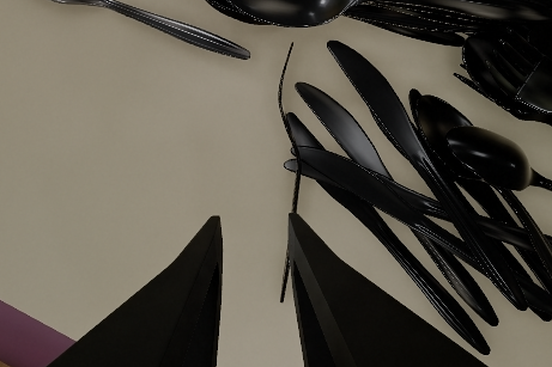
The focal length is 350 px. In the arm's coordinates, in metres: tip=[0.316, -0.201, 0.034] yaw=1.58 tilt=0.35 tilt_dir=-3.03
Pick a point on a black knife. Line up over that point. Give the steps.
Black knife: pixel (365, 187)
Where the gripper would land: (258, 172)
Error right in the image ≈ 0.058 m
Error up in the image ≈ -0.008 m
Image right, in the arm's axes = (cos(yaw), sin(yaw)) = (cos(1.58), sin(1.58)) = (-0.009, 1.000)
Image up, in the arm's axes = (-sin(yaw), cos(yaw)) = (-1.000, -0.009)
Move = error right × image right + error up × image up = 0.058 × (-0.009, 1.000) + (-0.008) × (-1.000, -0.009) = (0.007, 0.058) m
Target = tip + move = (0.316, -0.201) + (0.007, 0.058) = (0.323, -0.143) m
Distance to move = √(0.007² + 0.058²) = 0.058 m
Lined up already (within 0.02 m)? 0.058 ≥ 0.02, so no
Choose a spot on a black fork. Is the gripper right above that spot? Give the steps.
Black fork: pixel (284, 118)
Where the gripper would land: (258, 172)
Error right in the image ≈ 0.014 m
Error up in the image ≈ 0.032 m
Image right, in the arm's axes = (cos(yaw), sin(yaw)) = (cos(1.58), sin(1.58)) = (-0.009, 1.000)
Image up, in the arm's axes = (-sin(yaw), cos(yaw)) = (-1.000, -0.009)
Move = error right × image right + error up × image up = 0.014 × (-0.009, 1.000) + 0.032 × (-1.000, -0.009) = (-0.032, 0.014) m
Target = tip + move = (0.316, -0.201) + (-0.032, 0.014) = (0.284, -0.187) m
Distance to move = √((-0.032)² + 0.014²) = 0.035 m
Lined up (within 0.02 m)? 0.035 ≥ 0.02, so no
